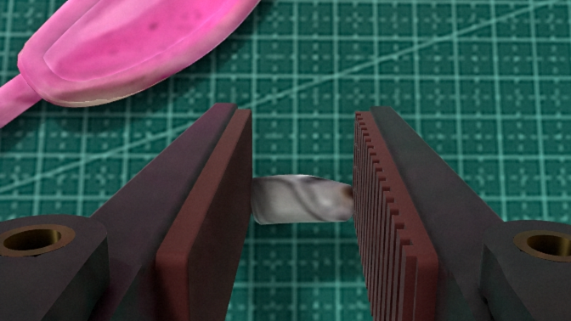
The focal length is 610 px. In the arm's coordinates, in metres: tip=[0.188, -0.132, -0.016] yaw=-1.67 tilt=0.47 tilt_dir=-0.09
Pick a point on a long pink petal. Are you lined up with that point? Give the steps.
Long pink petal: pixel (138, 42)
Spot straight below the gripper: (303, 179)
Error right in the picture ≈ -0.038 m
Error up in the picture ≈ 0.030 m
Picture right, in the arm's axes = (cos(yaw), sin(yaw)) = (cos(-1.67), sin(-1.67)) = (-0.099, -0.995)
Picture up, in the arm's axes = (-sin(yaw), cos(yaw)) = (0.995, -0.099)
Move = error right × picture right + error up × picture up = -0.038 × (-0.099, -0.995) + 0.030 × (0.995, -0.099) = (0.034, 0.035) m
Target = tip + move = (0.188, -0.132) + (0.034, 0.035) = (0.222, -0.097) m
Length of the move = √(0.034² + 0.035²) = 0.049 m
Lined up (within 0.02 m)? 0.049 ≥ 0.02, so no
